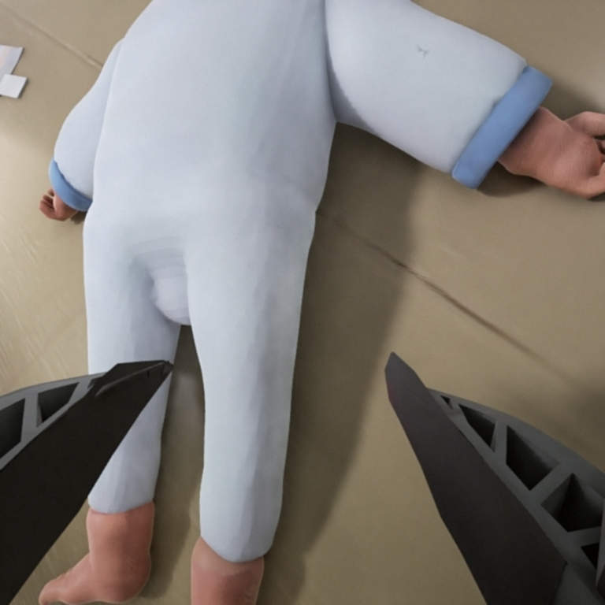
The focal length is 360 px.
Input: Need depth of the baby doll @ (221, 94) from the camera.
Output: 18.7 centimetres
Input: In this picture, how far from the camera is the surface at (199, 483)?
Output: 24.7 centimetres
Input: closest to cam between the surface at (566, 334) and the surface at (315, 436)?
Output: the surface at (566, 334)
